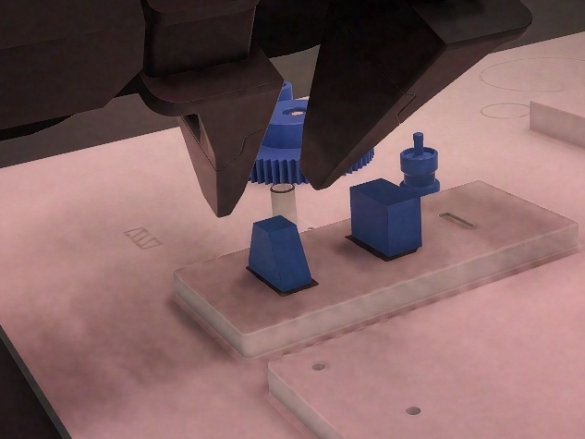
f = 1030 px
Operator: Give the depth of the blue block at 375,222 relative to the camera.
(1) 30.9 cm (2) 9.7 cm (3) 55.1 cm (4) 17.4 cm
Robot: (1) 30.9 cm
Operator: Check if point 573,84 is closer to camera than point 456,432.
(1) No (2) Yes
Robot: (1) No
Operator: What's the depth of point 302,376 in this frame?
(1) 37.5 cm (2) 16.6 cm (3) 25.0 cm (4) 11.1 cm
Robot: (3) 25.0 cm
